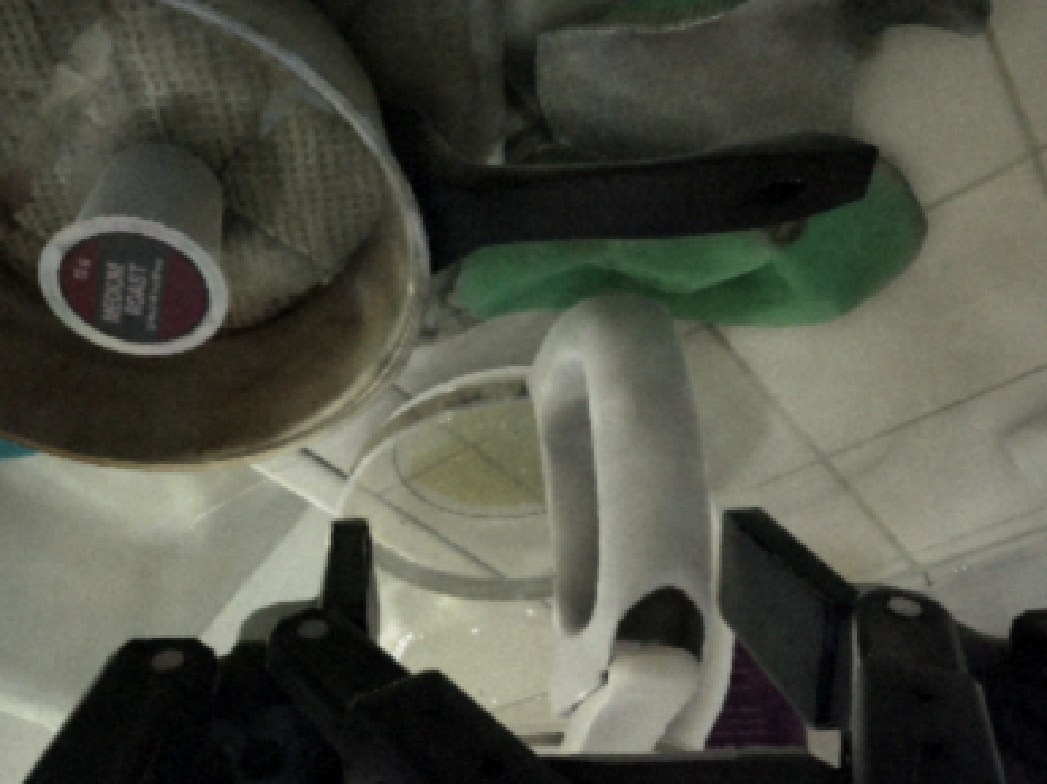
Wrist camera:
the coffee pod real width: 45 mm
camera range to the coffee pod: 230 mm
